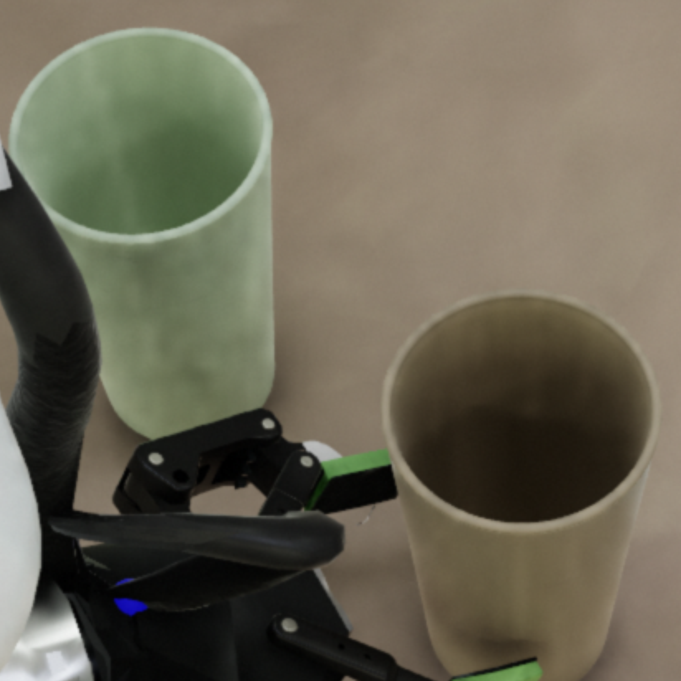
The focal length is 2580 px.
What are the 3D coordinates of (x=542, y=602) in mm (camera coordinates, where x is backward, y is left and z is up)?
(-840, -66, -85)

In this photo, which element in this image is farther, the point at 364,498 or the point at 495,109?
the point at 495,109

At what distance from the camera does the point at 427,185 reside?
1.05 m

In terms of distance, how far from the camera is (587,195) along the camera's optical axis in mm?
1040

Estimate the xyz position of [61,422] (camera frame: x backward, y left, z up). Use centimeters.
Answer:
(-69.9, 7.5, -2.2)

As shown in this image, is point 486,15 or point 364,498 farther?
point 486,15

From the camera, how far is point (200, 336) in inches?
35.95

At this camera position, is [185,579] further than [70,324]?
Yes

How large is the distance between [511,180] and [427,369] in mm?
222

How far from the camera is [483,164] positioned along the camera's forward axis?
3.446 feet

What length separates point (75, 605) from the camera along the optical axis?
78.0 centimetres

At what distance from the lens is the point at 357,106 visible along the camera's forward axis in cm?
106.9

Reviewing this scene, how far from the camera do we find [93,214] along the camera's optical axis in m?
0.95

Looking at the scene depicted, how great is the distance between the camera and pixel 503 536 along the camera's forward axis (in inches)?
31.10

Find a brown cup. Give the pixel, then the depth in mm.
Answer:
(518,382), 869 mm

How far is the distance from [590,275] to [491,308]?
194mm

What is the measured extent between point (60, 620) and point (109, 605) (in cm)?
2.3
